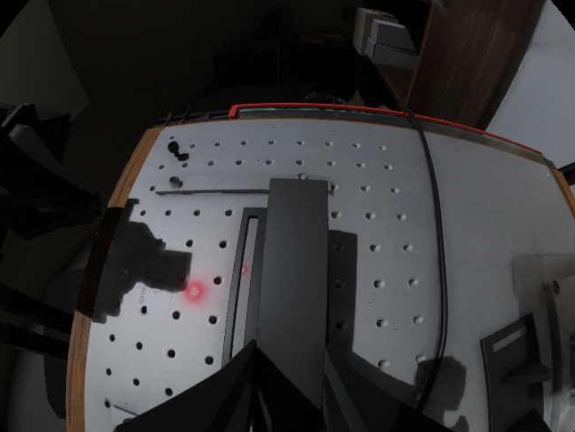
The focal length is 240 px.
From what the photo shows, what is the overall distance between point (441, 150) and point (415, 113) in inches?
15.97

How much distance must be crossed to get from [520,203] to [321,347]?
0.263m

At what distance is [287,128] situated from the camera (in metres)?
0.219

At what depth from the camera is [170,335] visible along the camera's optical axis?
0.123 m

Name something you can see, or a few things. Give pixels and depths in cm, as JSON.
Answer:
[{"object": "black finned fixture plate", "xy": [519, 359], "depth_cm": 9.3}, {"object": "silver strip", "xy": [228, 181], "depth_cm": 17.9}, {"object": "black usb cable", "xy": [440, 251], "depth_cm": 14.2}, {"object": "black angle bracket", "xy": [280, 368], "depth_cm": 8.5}]

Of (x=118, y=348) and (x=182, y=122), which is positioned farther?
(x=182, y=122)

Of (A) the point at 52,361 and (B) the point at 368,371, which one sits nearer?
(B) the point at 368,371

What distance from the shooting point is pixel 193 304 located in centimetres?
13.4

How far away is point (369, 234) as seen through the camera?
157 millimetres

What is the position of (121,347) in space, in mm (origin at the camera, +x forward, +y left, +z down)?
(115, 111, 85)

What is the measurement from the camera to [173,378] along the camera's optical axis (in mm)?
108

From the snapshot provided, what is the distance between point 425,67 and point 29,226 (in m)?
0.671

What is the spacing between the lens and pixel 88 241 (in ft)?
3.448

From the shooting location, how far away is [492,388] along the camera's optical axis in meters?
0.087

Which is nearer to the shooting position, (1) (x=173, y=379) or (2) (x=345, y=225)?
(1) (x=173, y=379)

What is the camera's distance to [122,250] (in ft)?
0.504

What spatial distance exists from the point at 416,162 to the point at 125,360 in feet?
0.919

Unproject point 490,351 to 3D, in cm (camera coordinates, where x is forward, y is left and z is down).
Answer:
(10.2, -13.9, 8.9)
